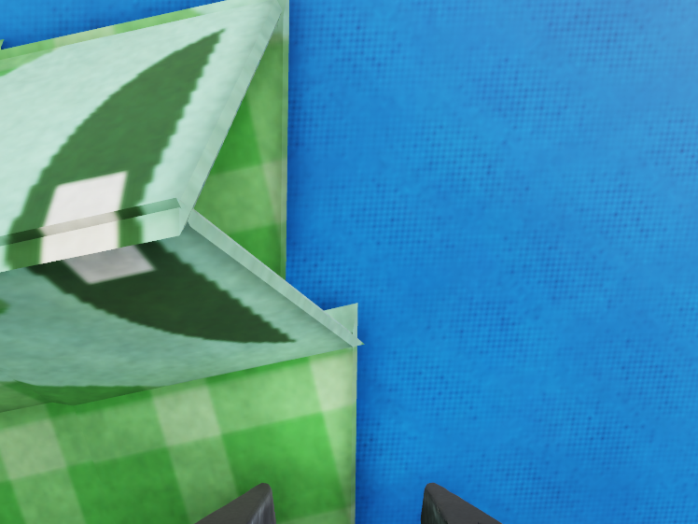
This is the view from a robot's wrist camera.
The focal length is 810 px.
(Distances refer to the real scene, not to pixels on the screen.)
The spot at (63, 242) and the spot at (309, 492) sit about 10.6 centimetres from each other.
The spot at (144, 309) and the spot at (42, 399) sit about 5.9 centimetres from each other.
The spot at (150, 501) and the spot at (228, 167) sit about 8.6 centimetres from each other.
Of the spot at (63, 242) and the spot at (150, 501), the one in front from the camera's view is the spot at (63, 242).
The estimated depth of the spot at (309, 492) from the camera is 20.3 centimetres.
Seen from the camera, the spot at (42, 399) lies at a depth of 19.3 centimetres.
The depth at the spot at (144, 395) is 19.7 centimetres.
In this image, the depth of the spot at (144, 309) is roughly 15.3 centimetres.
